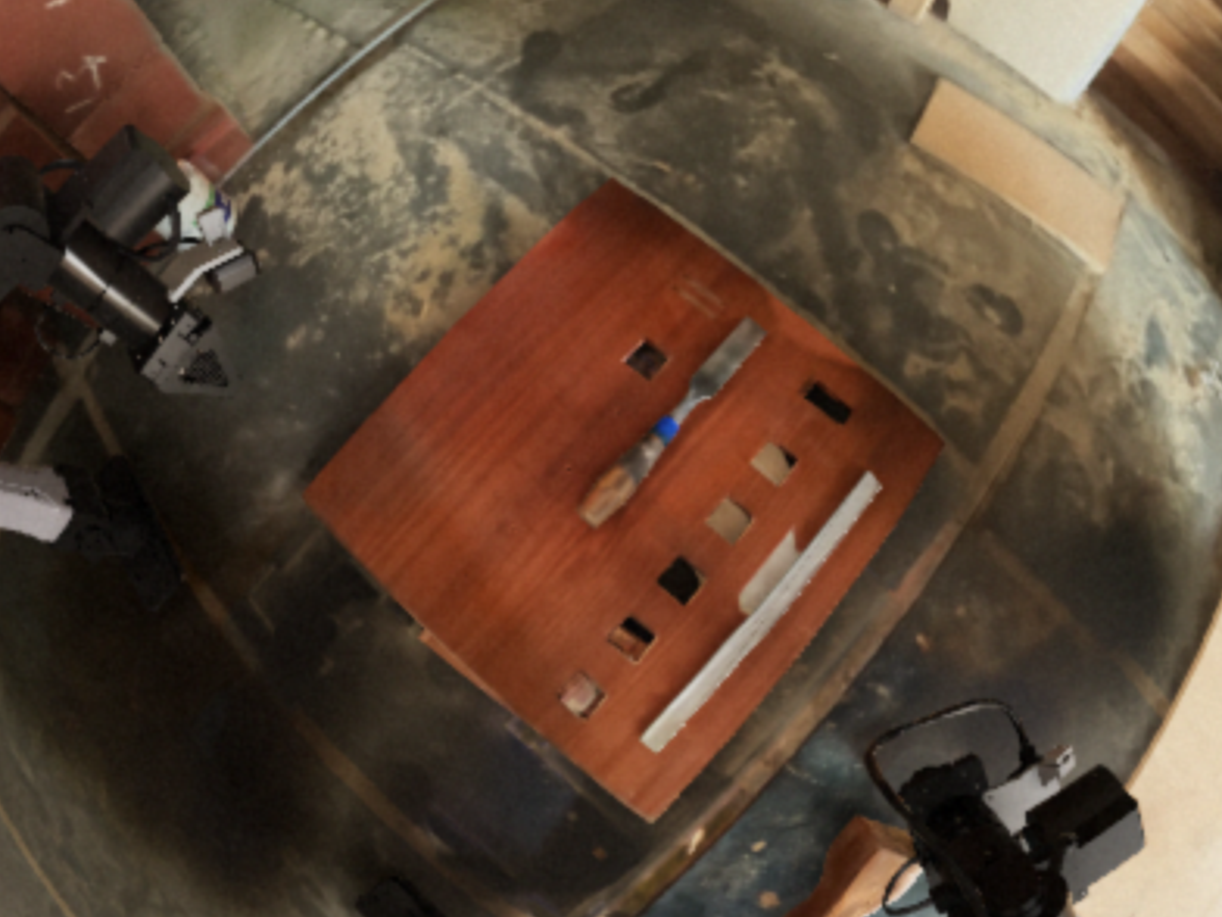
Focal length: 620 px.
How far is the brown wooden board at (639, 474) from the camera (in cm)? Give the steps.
Physical size ≈ 48.4 cm
Edge pixels: (468, 670), (787, 305)
Size in pixels = √((787 − 468)² + (670 − 305)²) = 485 px
Depth = focal length × physical size / size in pixels = 620 × 48.4 / 485 = 61.9 cm
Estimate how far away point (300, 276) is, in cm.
65.5
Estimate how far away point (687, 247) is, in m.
0.629
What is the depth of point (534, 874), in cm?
52.7
